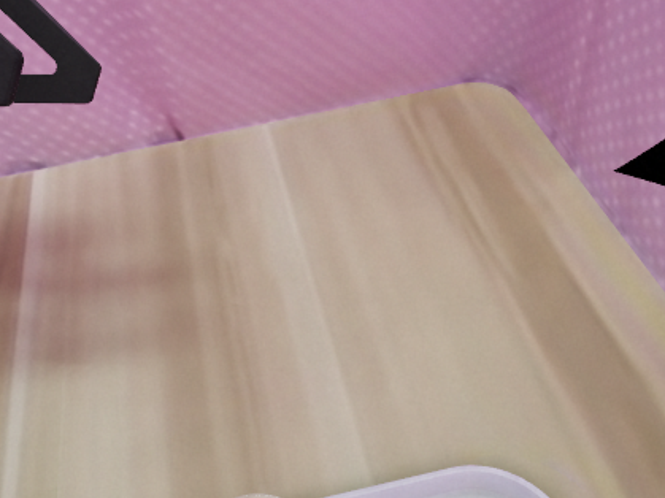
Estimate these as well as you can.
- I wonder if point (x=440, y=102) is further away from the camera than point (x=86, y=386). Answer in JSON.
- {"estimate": true}
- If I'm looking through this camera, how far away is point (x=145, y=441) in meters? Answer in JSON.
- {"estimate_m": 0.313}
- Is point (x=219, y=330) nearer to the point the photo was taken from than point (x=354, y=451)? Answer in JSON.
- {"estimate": false}
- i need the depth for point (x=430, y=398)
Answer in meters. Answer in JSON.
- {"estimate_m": 0.323}
